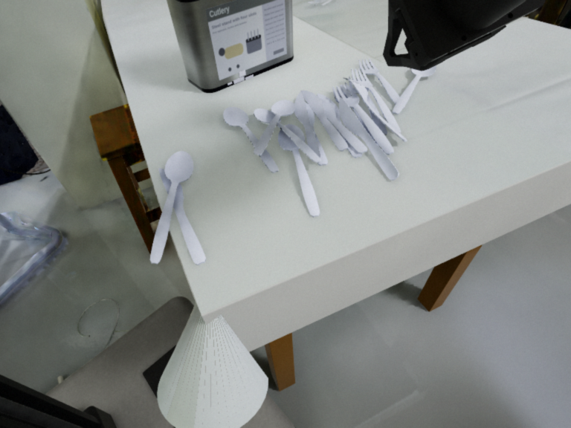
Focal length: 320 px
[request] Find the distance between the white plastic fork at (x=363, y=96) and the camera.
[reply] 42.5 cm.
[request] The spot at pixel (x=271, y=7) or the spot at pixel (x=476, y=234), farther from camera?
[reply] The spot at pixel (x=271, y=7).
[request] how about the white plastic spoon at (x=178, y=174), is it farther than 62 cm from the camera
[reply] No.
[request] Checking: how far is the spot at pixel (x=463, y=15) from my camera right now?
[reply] 23.1 cm.
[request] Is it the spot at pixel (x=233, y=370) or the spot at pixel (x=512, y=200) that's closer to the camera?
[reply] The spot at pixel (x=233, y=370).
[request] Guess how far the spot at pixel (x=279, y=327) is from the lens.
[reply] 33.4 cm.
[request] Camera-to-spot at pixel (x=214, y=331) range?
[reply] 25.8 cm.
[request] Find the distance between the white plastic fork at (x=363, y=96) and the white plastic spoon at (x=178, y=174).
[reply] 25.8 cm.
